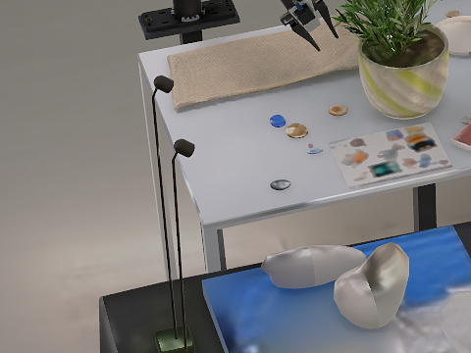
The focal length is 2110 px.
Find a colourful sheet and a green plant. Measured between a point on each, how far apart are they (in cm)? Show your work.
Colourful sheet: pixel (407, 143), depth ≈ 418.9 cm
Green plant: pixel (409, 74), depth ≈ 414.9 cm
Difference across the image ≈ 13.6 cm
Depth difference = 418.9 − 414.9 = 4.0 cm
Straight-line distance = √(difference across the image² + depth difference²) = √(13.6² + 4.0²) = 14.2 cm
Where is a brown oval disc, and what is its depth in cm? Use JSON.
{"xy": [298, 131], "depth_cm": 423.9}
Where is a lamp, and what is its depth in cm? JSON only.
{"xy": [163, 343], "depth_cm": 377.0}
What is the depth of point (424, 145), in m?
4.18
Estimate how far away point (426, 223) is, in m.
5.09
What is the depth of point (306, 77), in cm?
436.6
